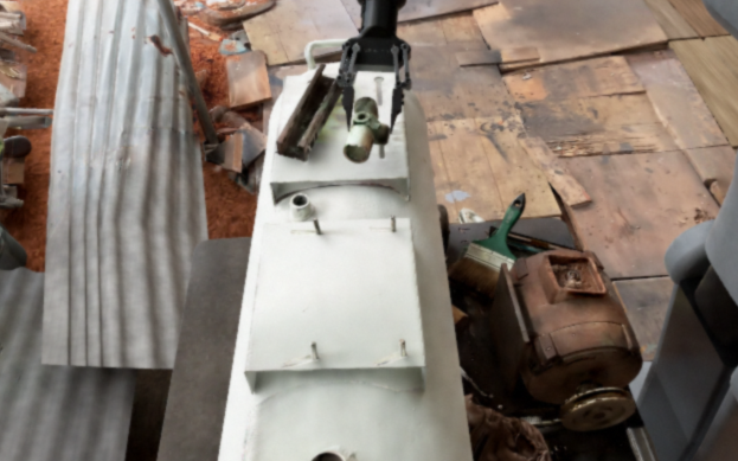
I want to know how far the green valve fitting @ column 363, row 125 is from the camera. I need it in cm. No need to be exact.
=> 77
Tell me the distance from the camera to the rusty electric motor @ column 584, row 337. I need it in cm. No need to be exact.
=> 85
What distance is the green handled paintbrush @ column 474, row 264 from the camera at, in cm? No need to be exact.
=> 113
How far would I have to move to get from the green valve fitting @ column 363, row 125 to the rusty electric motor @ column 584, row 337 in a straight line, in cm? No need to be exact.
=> 43
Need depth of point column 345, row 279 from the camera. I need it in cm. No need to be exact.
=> 67
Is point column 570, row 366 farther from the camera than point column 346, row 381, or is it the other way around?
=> point column 570, row 366
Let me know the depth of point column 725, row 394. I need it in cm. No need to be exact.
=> 91
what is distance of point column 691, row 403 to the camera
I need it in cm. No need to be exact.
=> 101
